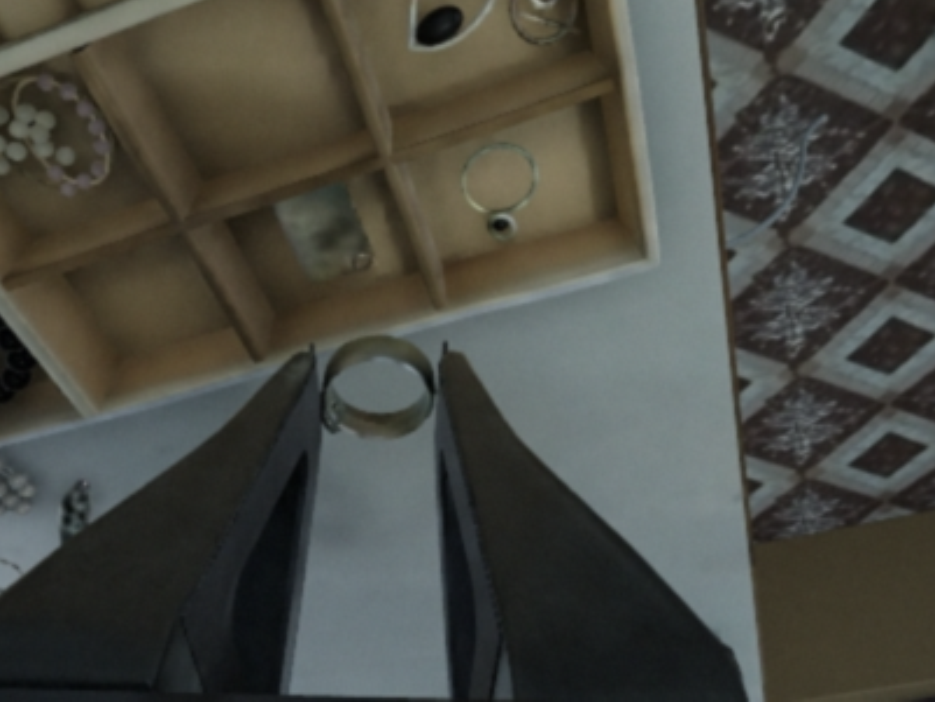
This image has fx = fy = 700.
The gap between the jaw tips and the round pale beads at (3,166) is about 9.9 cm.
